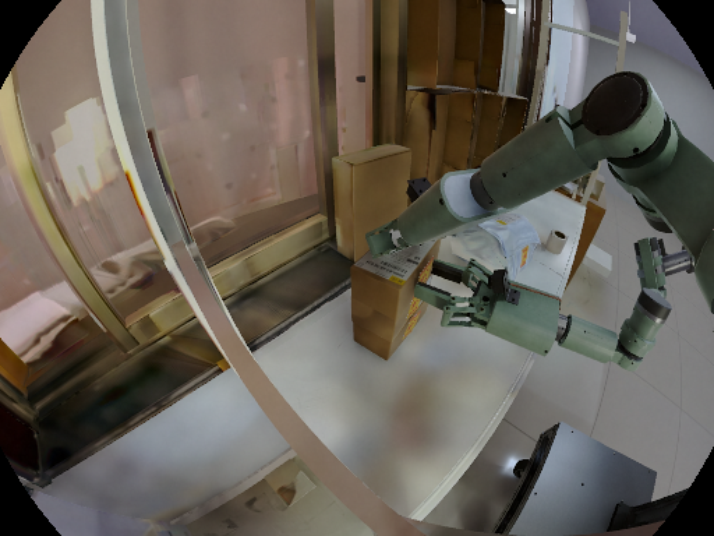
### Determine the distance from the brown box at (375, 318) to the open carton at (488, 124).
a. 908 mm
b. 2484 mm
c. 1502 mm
a

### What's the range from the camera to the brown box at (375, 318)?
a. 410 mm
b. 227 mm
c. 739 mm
a

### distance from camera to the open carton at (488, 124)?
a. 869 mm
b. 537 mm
a

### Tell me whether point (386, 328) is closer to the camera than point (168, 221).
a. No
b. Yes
a

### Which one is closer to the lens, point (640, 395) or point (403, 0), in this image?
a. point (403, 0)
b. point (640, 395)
a

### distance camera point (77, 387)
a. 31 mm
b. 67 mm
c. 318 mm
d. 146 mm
c

